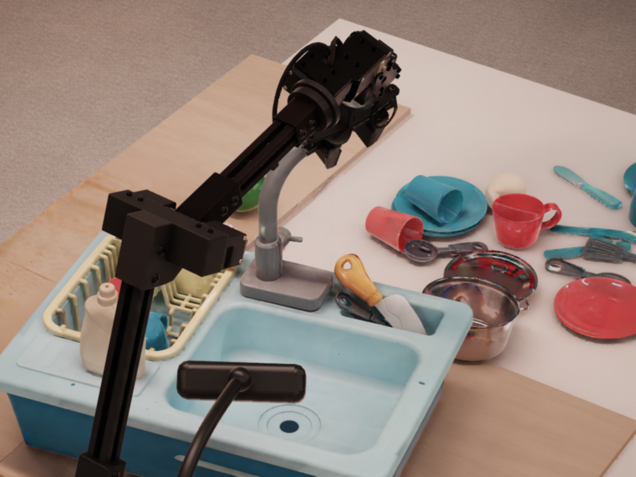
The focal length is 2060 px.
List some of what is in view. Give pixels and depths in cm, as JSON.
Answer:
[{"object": "red plate", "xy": [613, 310], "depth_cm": 217.1}, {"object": "teal knife", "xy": [574, 179], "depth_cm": 236.9}, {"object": "gray utensil", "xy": [418, 249], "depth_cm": 225.1}, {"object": "red mug", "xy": [520, 231], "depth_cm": 223.8}, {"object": "yellow handled white utensil", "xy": [402, 307], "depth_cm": 198.5}, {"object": "teal utensil", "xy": [566, 251], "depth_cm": 225.3}]

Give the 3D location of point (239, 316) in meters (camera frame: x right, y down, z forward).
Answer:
(-0.076, 0.075, 1.989)

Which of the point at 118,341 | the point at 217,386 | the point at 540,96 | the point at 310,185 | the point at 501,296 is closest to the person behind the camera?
the point at 217,386

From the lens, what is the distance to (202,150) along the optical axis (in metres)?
2.399

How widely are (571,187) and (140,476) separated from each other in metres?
0.683

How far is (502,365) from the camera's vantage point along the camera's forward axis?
2098 millimetres

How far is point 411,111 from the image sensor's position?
249.0 centimetres

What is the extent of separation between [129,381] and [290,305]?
34.8cm

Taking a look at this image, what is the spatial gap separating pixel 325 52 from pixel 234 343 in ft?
1.213

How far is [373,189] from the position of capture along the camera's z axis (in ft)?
7.718

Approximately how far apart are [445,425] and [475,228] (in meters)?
0.347

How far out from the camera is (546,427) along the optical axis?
2009 millimetres

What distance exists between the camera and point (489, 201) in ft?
7.546

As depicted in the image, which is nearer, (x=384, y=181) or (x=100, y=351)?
(x=100, y=351)

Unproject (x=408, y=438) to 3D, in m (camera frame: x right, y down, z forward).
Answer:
(0.081, 0.178, 1.833)

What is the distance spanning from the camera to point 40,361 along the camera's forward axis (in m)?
1.904

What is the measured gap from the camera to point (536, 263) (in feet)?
7.357

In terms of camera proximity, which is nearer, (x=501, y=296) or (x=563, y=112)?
(x=501, y=296)
